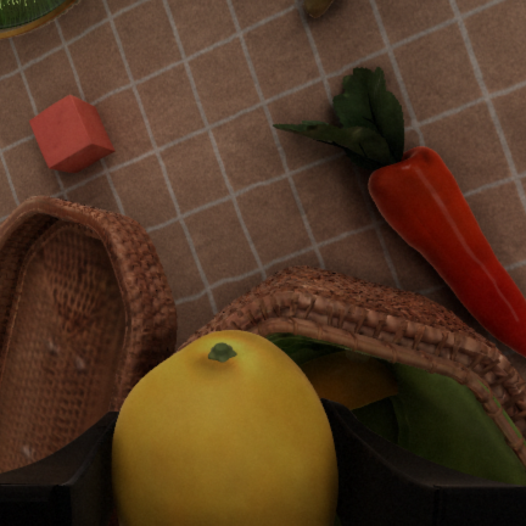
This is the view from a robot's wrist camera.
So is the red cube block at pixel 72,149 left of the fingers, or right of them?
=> The red cube block at pixel 72,149? left.
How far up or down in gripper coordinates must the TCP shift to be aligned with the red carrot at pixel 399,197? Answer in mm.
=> The gripper should go 76 mm up.
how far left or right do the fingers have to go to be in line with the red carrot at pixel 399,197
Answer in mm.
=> Close to 99 mm to the right.
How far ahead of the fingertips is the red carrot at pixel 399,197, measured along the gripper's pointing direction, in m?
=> 0.116 m more.
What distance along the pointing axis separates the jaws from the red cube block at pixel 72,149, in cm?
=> 17.6 cm forward.
